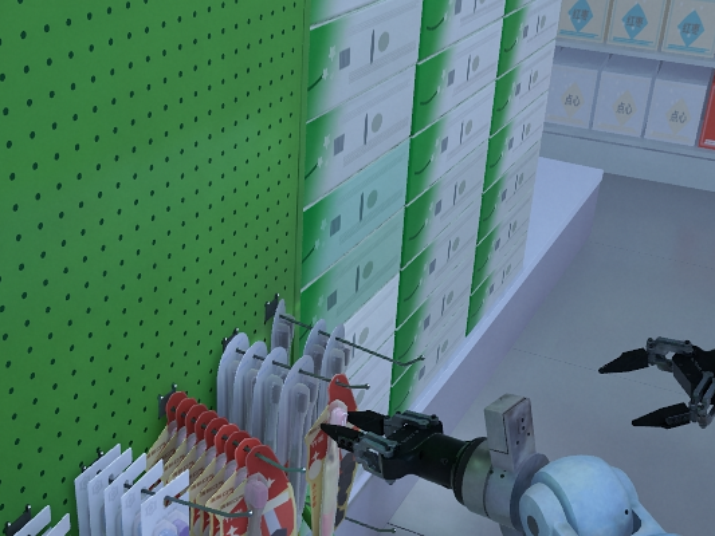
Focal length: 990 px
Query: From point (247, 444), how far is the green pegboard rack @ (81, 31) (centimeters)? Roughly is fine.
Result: That's roughly 43 cm.
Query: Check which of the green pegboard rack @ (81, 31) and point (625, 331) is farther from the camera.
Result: That would be point (625, 331).
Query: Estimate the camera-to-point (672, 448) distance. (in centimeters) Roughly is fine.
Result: Depth: 232 cm.
